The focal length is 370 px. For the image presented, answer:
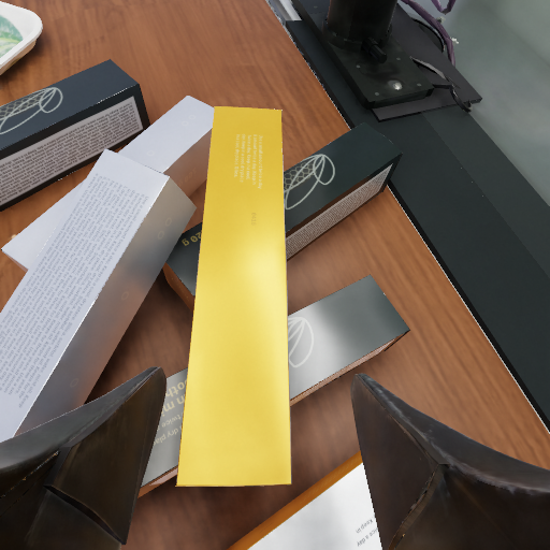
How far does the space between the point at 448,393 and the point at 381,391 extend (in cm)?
13.7

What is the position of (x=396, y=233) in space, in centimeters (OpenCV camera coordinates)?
(9.4, -3.2, 28.4)

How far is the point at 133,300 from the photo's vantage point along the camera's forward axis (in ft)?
0.64

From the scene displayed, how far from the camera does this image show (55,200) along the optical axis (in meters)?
0.28

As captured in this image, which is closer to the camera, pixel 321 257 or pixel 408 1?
pixel 321 257

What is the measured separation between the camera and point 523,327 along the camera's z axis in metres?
0.25

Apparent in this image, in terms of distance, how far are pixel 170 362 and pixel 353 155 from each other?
185 mm

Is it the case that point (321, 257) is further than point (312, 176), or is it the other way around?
point (321, 257)

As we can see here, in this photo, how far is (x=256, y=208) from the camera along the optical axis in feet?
0.57

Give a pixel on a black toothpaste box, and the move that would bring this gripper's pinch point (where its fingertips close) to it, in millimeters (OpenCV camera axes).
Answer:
[323,351], offset (34, 5, 51)

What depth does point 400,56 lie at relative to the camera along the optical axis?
36.1 centimetres

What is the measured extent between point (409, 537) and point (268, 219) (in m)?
0.13

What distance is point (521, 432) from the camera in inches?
8.78

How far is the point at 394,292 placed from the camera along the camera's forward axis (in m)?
0.26

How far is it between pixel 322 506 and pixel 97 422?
0.12m

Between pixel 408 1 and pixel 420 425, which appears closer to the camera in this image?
pixel 420 425

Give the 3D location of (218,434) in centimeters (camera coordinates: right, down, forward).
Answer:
(-2.0, 5.5, 12.8)

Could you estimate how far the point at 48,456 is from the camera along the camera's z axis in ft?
0.24
